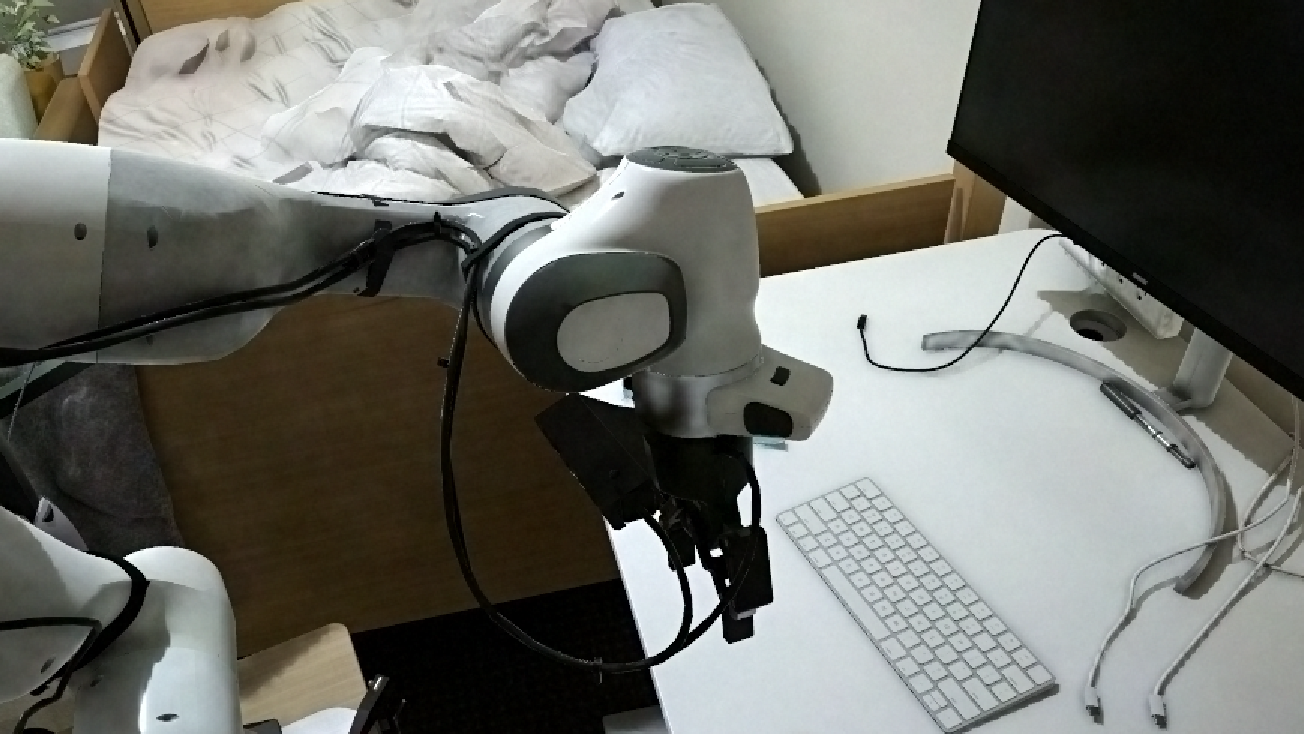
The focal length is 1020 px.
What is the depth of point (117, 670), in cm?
68.9
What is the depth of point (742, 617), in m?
0.713
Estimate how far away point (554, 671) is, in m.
2.029
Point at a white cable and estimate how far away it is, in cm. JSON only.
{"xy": [1090, 698], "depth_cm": 87.0}
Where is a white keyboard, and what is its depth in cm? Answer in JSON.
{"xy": [866, 553], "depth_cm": 101.1}
